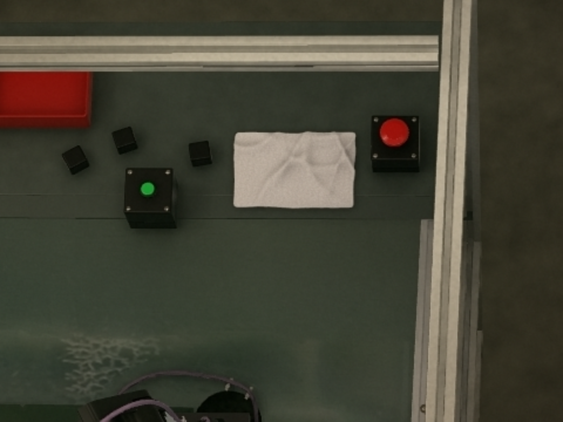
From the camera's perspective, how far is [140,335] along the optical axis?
3.99m

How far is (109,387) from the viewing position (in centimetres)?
397.3

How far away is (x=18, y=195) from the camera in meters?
4.07

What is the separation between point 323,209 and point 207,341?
0.829 feet

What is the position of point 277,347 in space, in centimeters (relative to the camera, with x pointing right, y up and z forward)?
(-0.6, -19.2, 397.3)

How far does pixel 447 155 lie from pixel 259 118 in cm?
113.2

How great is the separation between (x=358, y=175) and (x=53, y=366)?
1.681 feet

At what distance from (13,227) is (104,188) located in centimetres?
14.3

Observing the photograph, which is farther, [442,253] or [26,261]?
[26,261]

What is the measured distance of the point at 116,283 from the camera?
4.02 m

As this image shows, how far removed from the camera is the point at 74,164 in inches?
159.13

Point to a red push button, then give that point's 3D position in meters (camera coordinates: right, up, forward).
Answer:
[397,151], at (0.163, 0.083, 3.983)

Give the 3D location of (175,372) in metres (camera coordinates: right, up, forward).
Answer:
(-0.148, -0.226, 3.948)

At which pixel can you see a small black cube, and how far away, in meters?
(124, 140), 4.048 meters

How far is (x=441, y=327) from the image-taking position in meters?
2.91

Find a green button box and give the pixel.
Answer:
[149,204]

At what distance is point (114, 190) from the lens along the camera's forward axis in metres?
4.06

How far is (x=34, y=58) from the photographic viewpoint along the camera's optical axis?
2990 millimetres

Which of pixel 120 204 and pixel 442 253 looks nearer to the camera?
pixel 442 253

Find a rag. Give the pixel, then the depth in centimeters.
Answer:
(262, 181), 404.0 centimeters
